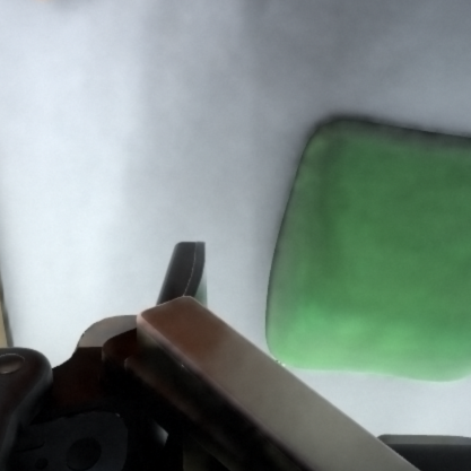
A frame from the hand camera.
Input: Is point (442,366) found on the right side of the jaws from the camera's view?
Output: yes
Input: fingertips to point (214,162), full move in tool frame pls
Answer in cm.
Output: left 5.0 cm, down 1.1 cm, forward 10.7 cm
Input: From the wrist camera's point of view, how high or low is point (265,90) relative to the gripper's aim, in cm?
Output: up 1.5 cm
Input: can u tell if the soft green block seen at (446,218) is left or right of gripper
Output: right
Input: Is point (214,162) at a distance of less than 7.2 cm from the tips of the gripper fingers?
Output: no
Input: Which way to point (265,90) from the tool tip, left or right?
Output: left
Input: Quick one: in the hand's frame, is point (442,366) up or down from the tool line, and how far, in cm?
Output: down 6.4 cm
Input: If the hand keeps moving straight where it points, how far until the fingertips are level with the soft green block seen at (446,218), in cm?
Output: 7.2 cm
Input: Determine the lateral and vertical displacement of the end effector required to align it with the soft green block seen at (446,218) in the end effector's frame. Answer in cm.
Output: right 2.9 cm, down 2.0 cm
